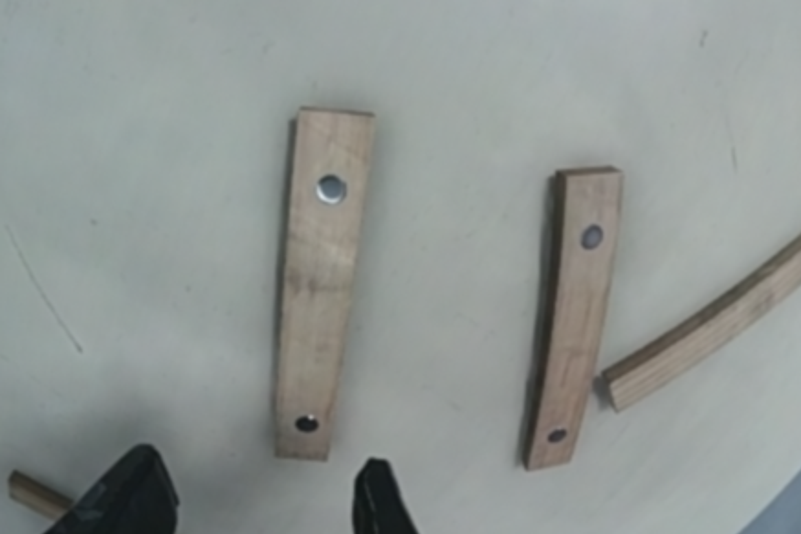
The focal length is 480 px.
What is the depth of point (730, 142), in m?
0.116
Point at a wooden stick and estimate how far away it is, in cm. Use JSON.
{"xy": [325, 301], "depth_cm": 12.1}
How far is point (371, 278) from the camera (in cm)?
12.8
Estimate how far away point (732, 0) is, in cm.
10.2
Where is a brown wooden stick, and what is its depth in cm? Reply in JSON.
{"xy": [46, 507], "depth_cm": 15.7}
